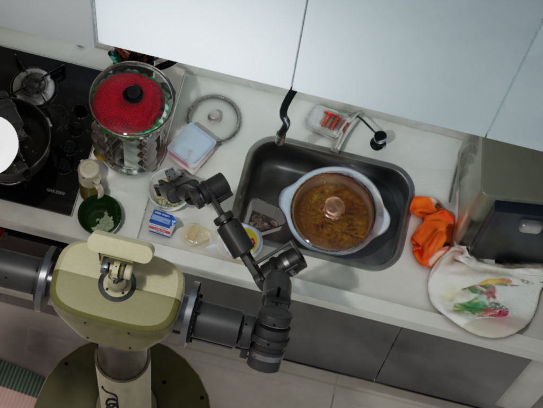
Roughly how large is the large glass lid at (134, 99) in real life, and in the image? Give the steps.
Real span ≈ 24.0 cm
Opposite edges: (88, 99), (175, 99)
Span in the image = 175 - 88 = 87 px
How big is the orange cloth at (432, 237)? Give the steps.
Real span ≈ 20.6 cm
Opposite edges: (431, 197), (434, 265)
Span in the image = sqrt((434 - 431)^2 + (265 - 197)^2) = 68 px
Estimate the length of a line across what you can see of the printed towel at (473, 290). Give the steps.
Real span ≈ 31.9 cm
Opposite edges: (429, 277), (535, 310)
Span in the image = sqrt((535 - 429)^2 + (310 - 277)^2) = 111 px
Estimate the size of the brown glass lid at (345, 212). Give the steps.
Real span ≈ 25.3 cm
Opposite edges: (290, 212), (375, 212)
Span in the image = 375 - 290 = 85 px
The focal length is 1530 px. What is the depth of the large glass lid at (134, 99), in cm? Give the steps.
Depth = focal length * real span / span in the image = 1530 * 24.0 / 87 = 422.1 cm
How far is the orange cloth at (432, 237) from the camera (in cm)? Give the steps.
Depth = focal length * real span / span in the image = 1530 * 20.6 / 68 = 463.5 cm
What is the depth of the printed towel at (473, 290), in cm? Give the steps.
Depth = focal length * real span / span in the image = 1530 * 31.9 / 111 = 439.7 cm
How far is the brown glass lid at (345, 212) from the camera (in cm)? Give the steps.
Depth = focal length * real span / span in the image = 1530 * 25.3 / 85 = 455.4 cm
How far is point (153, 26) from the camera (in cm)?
358.3
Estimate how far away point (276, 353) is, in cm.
375.5
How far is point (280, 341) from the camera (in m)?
3.74
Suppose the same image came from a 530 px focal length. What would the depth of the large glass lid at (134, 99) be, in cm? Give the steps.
Depth = focal length * real span / span in the image = 530 * 24.0 / 87 = 146.2 cm
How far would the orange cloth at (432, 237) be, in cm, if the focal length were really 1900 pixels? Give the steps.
Depth = focal length * real span / span in the image = 1900 * 20.6 / 68 = 575.6 cm
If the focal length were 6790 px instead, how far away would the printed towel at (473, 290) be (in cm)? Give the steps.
Depth = focal length * real span / span in the image = 6790 * 31.9 / 111 = 1951.4 cm
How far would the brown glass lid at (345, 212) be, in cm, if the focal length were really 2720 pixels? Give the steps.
Depth = focal length * real span / span in the image = 2720 * 25.3 / 85 = 809.6 cm
